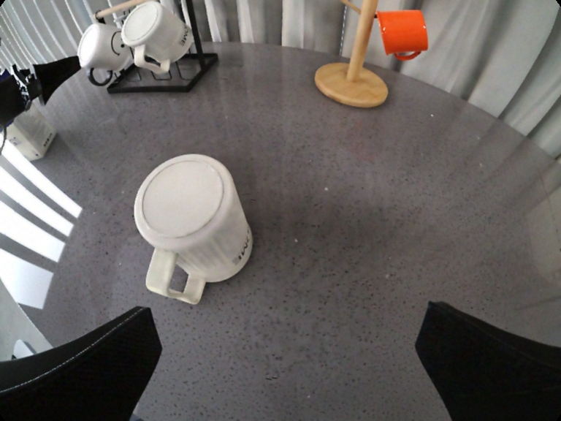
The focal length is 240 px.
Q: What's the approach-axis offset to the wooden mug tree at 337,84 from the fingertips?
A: It's 32 centimetres.
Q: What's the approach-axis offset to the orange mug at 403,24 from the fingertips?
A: It's 21 centimetres.
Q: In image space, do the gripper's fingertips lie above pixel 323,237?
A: No.
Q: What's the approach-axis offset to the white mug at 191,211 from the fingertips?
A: It's 8 centimetres.
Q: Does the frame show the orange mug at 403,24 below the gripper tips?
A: No.
